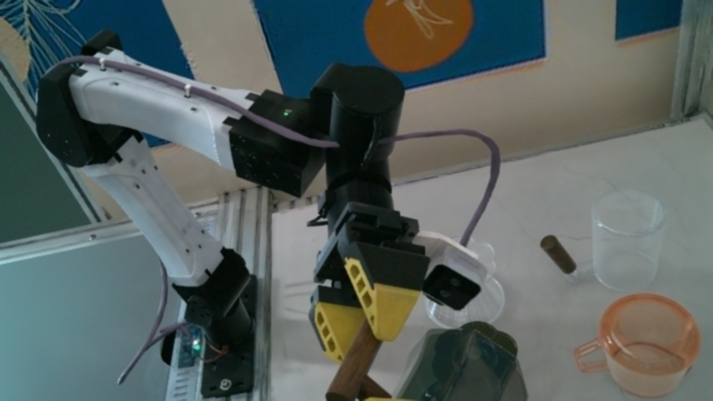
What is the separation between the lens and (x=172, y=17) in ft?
3.206

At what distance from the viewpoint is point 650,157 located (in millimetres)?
1047

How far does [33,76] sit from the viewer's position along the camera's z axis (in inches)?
40.24

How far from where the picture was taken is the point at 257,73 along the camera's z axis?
1047 millimetres

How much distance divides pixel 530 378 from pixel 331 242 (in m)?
0.409

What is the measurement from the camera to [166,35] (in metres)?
0.995

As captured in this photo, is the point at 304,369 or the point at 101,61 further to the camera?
the point at 304,369

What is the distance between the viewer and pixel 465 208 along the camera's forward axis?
1.048m

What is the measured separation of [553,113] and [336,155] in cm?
66.1

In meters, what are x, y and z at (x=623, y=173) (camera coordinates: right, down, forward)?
(0.408, -0.042, 1.034)

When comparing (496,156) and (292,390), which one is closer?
(496,156)

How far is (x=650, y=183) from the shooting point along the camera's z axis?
3.300ft

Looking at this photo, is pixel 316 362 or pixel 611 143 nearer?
pixel 316 362

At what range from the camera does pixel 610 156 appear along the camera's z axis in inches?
42.03

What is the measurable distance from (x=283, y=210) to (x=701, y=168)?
25.78 inches

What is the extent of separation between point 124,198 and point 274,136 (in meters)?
0.266

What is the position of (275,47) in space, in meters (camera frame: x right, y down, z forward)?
(-0.123, -0.231, 1.020)

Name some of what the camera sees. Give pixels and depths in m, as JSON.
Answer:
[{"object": "orange jug", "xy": [644, 368], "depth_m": 0.703}, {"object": "clear carafe", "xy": [637, 230], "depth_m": 0.798}]
